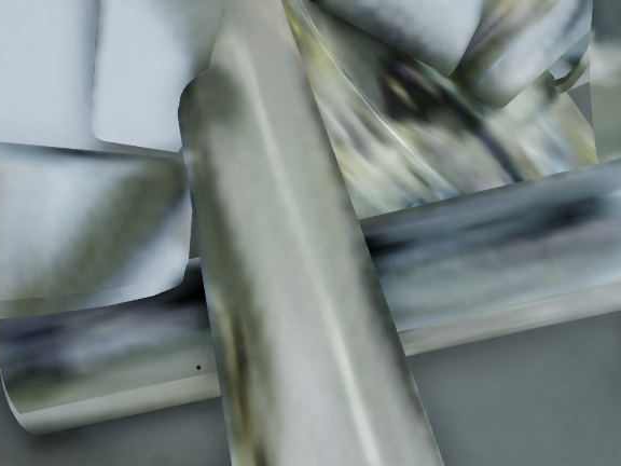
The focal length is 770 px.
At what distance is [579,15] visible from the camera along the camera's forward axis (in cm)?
9.3

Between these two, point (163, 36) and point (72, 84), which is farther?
point (72, 84)

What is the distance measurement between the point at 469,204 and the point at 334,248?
0.068ft

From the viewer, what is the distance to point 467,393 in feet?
0.29

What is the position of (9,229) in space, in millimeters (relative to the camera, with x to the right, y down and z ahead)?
(-18, 0, 46)

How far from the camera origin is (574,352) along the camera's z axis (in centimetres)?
9.6

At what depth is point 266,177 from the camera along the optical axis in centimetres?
5.6

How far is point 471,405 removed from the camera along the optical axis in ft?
0.28

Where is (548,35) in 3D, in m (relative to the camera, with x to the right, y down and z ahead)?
(0.029, -0.024, 0.095)

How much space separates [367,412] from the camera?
4.4 centimetres

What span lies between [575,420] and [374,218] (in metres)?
0.04

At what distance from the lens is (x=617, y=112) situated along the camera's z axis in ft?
0.29

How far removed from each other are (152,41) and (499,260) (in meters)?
0.03

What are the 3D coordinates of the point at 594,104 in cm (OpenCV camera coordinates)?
(3.5, -1.6, 9.7)

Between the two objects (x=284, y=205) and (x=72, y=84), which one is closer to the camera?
(x=284, y=205)

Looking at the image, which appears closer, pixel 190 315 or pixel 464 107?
pixel 190 315

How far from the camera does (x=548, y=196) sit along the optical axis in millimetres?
67

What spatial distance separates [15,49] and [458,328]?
0.06 m

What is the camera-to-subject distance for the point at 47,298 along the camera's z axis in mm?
50

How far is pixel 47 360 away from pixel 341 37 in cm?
4.6
